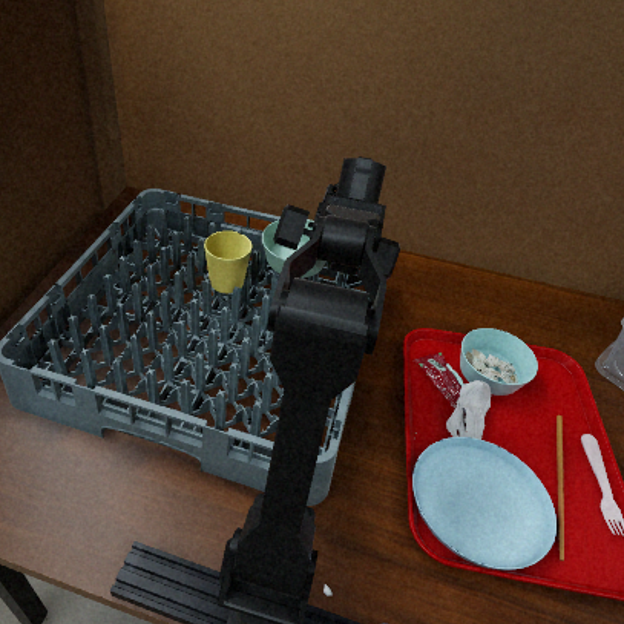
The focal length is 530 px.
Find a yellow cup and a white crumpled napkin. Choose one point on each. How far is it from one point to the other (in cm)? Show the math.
Yellow cup: pixel (223, 249), depth: about 89.9 cm
White crumpled napkin: pixel (474, 411), depth: about 79.3 cm
Offset in the image plane: about 46.0 cm
Depth offset = 89.9 - 79.3 = 10.6 cm
Total distance = sqrt(offset in the image plane^2 + depth offset^2) = sqrt(46.0^2 + 10.6^2) = 47.2 cm
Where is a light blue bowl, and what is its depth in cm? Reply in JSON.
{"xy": [505, 351], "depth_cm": 90.7}
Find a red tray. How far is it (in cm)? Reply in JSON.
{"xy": [598, 554], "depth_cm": 68.0}
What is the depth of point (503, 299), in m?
1.039
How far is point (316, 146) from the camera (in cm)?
105.5
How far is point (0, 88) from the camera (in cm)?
78.9
